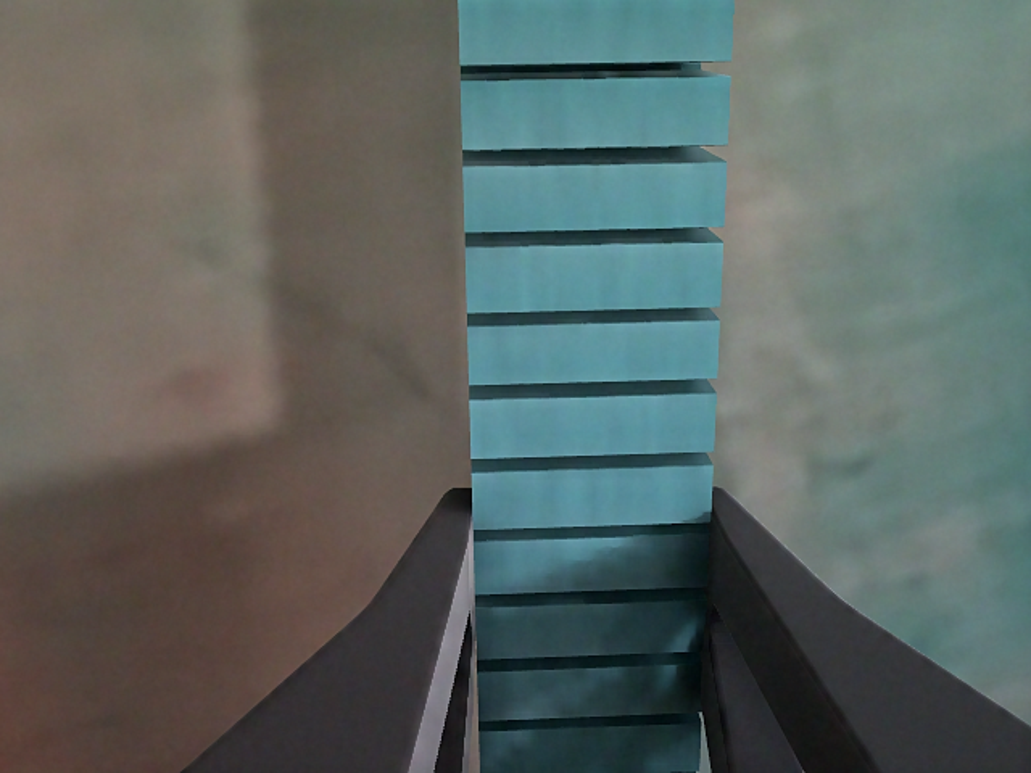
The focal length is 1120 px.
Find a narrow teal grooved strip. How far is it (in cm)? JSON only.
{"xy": [571, 640], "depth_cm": 12.9}
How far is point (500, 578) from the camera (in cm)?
12.6
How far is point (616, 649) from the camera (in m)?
0.130
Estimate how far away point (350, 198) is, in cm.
19.1
